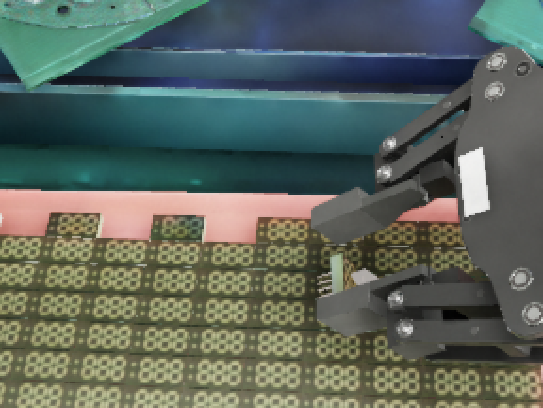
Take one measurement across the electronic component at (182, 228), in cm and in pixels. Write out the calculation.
Actual span ≈ 1.9 cm
Opposite edges: (151, 228), (205, 228)
Span in pixels = 205 - 151 = 54 px
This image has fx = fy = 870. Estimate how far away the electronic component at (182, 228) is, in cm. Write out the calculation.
Distance from the camera = focal length × actual span / span in pixels = 870 × 1.9 / 54 = 30.6 cm
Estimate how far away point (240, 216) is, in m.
0.315
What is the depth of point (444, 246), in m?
0.299
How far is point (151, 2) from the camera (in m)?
0.355
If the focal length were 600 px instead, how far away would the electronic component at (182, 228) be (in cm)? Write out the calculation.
Distance from the camera = focal length × actual span / span in pixels = 600 × 1.9 / 54 = 21.1 cm
